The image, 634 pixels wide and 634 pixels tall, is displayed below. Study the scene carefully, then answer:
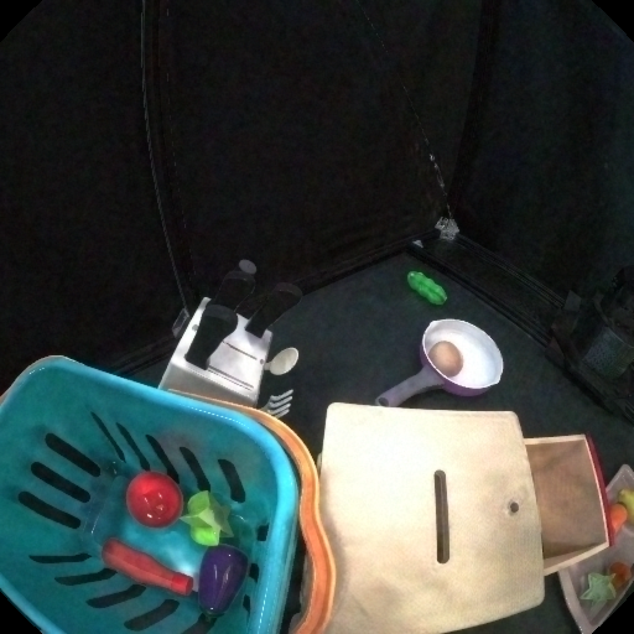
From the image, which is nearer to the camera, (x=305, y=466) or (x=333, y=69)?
(x=305, y=466)

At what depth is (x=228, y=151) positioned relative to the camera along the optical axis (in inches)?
10.32

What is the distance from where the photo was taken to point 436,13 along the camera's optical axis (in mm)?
256

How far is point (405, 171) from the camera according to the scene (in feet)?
1.501

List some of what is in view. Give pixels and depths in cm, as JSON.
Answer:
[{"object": "red ball", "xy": [149, 490], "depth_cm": 17.6}, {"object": "toy eggplant", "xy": [232, 571], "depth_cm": 14.8}, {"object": "toy knife", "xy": [277, 302], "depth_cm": 20.0}, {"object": "black knife handle", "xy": [235, 282], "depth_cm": 17.2}]

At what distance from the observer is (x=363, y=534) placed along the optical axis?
0.401ft

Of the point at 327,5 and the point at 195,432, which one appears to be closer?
the point at 195,432

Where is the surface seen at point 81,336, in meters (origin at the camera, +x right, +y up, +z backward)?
(-0.275, -0.022, -0.258)

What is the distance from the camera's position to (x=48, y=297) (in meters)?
0.210

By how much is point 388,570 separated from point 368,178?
468mm

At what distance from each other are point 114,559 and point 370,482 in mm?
223

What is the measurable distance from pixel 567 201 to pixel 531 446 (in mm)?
519

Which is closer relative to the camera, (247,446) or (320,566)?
(320,566)

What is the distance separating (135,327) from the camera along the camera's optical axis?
12.09 inches

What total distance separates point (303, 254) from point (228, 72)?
27.6 centimetres

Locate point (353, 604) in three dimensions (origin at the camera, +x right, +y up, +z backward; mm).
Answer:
(18, -143, -92)

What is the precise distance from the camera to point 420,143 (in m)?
0.435

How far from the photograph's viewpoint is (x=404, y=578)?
101 mm
